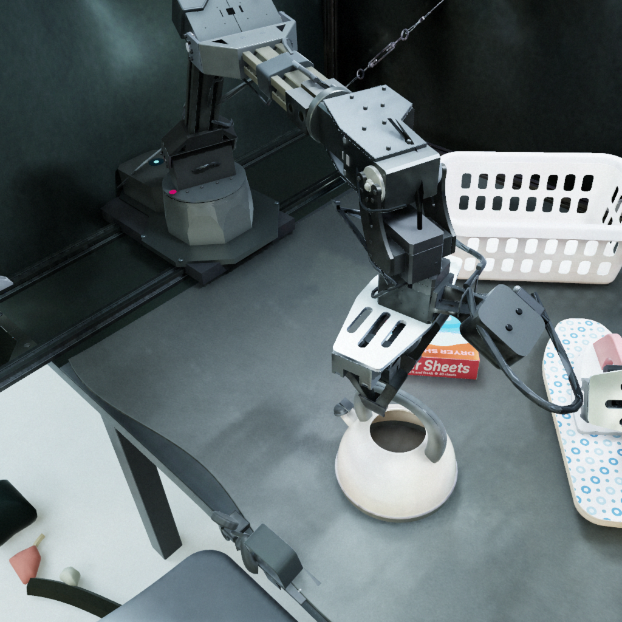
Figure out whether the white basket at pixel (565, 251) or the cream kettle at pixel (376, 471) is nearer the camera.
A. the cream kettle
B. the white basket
A

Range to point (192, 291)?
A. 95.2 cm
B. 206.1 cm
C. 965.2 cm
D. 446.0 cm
A

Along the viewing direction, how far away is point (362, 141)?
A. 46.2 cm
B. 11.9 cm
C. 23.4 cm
A

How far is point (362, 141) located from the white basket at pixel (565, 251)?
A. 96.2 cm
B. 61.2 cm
B

